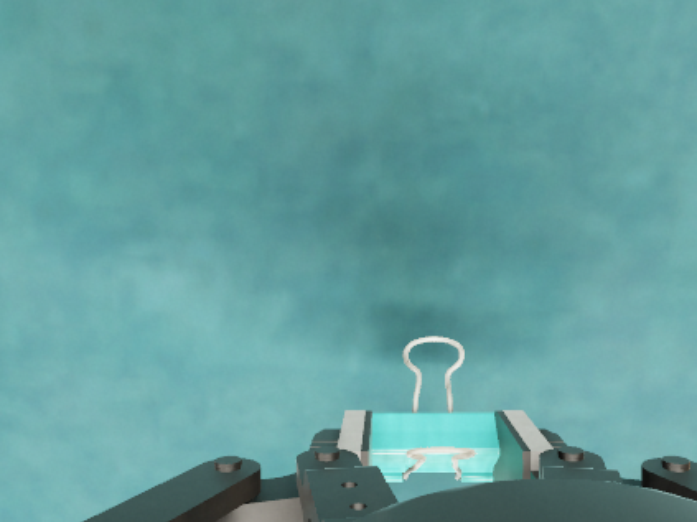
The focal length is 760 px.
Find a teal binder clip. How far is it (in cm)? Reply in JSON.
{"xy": [425, 450], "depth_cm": 16.2}
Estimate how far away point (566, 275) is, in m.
0.22
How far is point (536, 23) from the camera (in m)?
0.20
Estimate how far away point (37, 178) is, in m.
0.21
